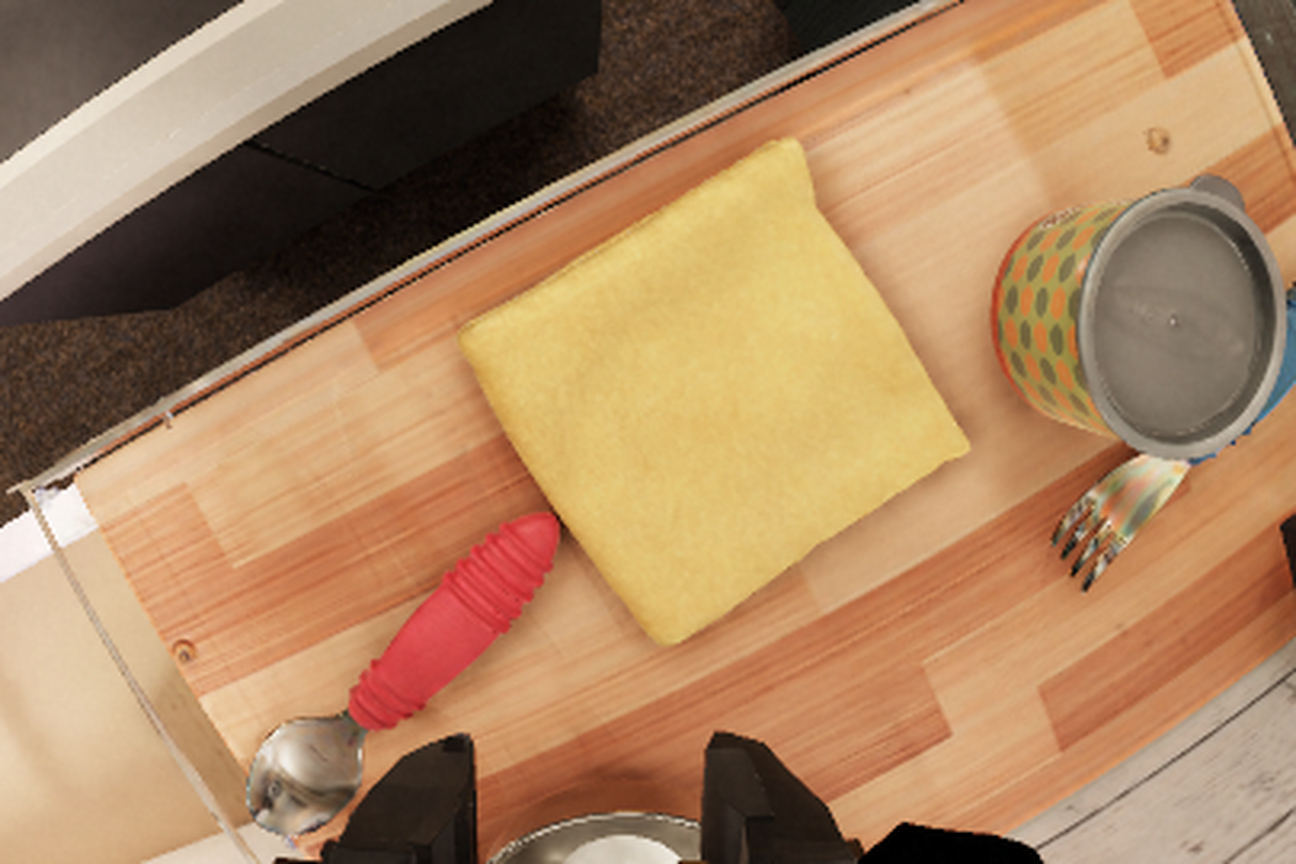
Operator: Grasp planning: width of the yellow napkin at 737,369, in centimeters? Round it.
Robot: 10 centimeters
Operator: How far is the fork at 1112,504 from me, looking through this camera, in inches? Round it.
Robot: 10 inches
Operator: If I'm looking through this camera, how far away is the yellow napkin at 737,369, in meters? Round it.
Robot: 0.24 meters
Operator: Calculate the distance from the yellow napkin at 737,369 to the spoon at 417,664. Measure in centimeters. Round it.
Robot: 12 centimeters
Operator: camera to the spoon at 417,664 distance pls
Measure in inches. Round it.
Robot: 10 inches
